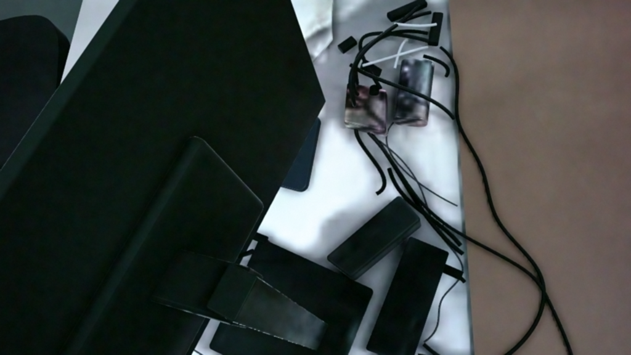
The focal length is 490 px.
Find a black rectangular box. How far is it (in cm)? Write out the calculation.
Location: (405, 306)
Endpoints: (387, 292), (430, 309)
Apparent size = √((430 − 387)² + (309 − 292)²) = 46 px
Actual size ≈ 5.6 cm
Depth = focal length × actual size ÷ apparent size = 490 × 5.6 ÷ 46 = 59.7 cm
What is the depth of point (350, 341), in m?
0.637
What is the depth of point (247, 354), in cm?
65.7
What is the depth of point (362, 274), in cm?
66.9
